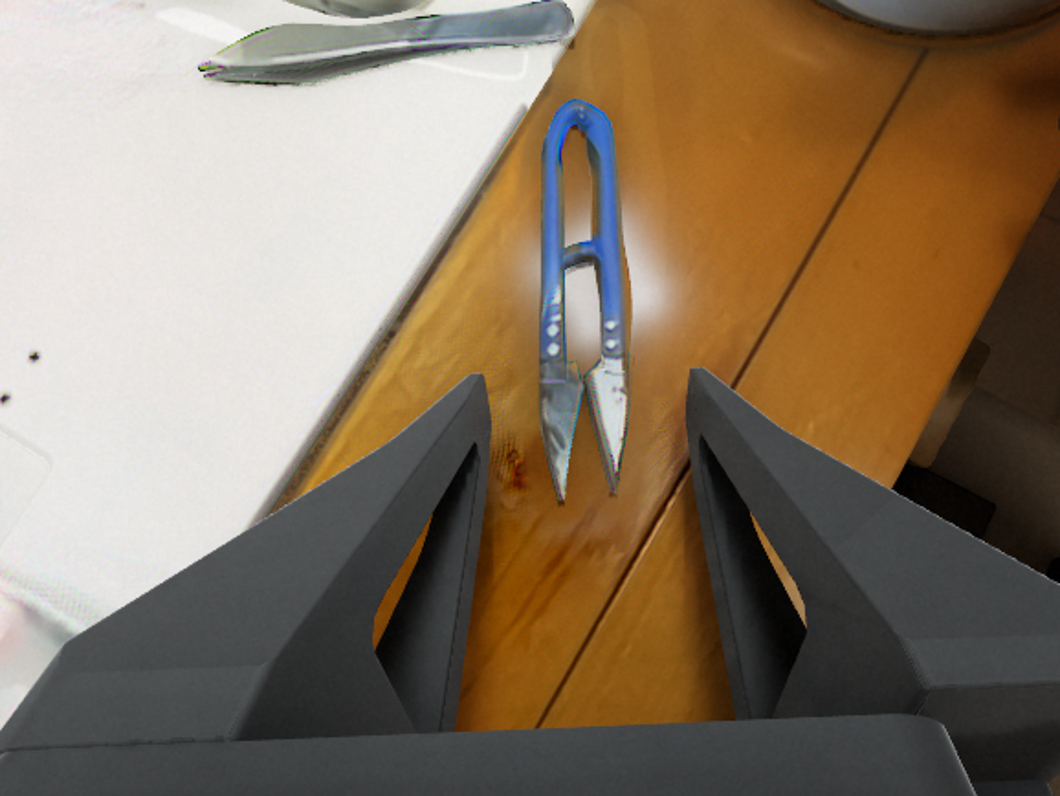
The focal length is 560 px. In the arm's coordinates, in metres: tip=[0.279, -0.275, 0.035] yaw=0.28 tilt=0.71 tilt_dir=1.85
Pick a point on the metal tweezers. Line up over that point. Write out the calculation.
Metal tweezers: pixel (266, 55)
Spot straight below the gripper: (588, 392)
Offset right in the image: about -0.086 m
Offset up in the image: about 0.095 m
Image right, in the arm's axes = (cos(yaw), sin(yaw)) = (cos(0.28), sin(0.28)) = (0.961, 0.276)
Image up, in the arm's axes = (-sin(yaw), cos(yaw)) = (-0.276, 0.961)
Move = offset right * image right + offset up * image up = -0.086 * (0.961, 0.276) + 0.095 * (-0.276, 0.961) = (-0.109, 0.068) m
New position = tip + move = (0.279, -0.275) + (-0.109, 0.068) = (0.170, -0.207) m
Length of the move = sqrt((-0.109)^2 + 0.068^2) = 0.128 m
Lined up already (within 0.02 m)? 0.128 >= 0.02, so no
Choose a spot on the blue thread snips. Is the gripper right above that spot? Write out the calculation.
Blue thread snips: pixel (609, 261)
Spot straight below the gripper: (588, 392)
Offset right in the image: about 0.006 m
Offset up in the image: about 0.036 m
Image right, in the arm's axes = (cos(yaw), sin(yaw)) = (cos(0.28), sin(0.28)) = (0.961, 0.276)
Image up, in the arm's axes = (-sin(yaw), cos(yaw)) = (-0.276, 0.961)
Move = offset right * image right + offset up * image up = 0.006 * (0.961, 0.276) + 0.036 * (-0.276, 0.961) = (-0.004, 0.036) m
New position = tip + move = (0.279, -0.275) + (-0.004, 0.036) = (0.275, -0.239) m
Length of the move = sqrt((-0.004)^2 + 0.036^2) = 0.036 m
Lined up (within 0.02 m)? 0.036 >= 0.02, so no
